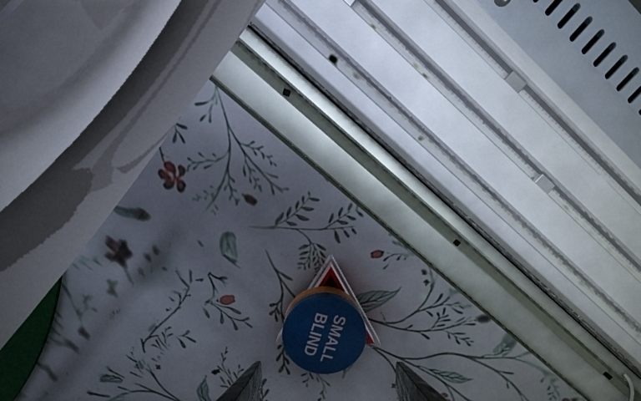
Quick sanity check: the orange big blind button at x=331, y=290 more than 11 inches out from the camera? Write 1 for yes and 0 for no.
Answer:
0
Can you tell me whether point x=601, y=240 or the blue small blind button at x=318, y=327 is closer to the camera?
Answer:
The blue small blind button at x=318, y=327, by the look of it.
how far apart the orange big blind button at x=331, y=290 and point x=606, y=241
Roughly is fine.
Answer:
Somewhere around 8 inches.
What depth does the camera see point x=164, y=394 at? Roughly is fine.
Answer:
6 inches.
